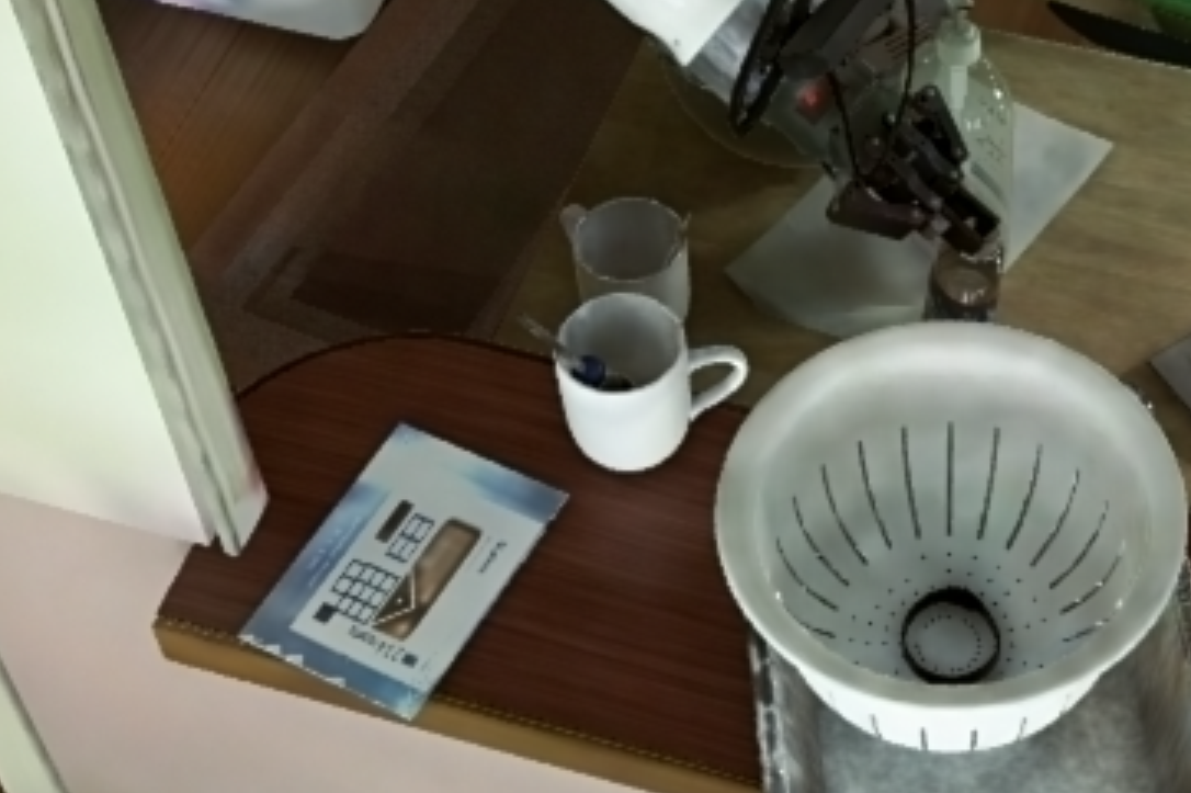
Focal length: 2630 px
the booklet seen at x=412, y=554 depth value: 1.7 m.
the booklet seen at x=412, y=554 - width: 0.2 m.
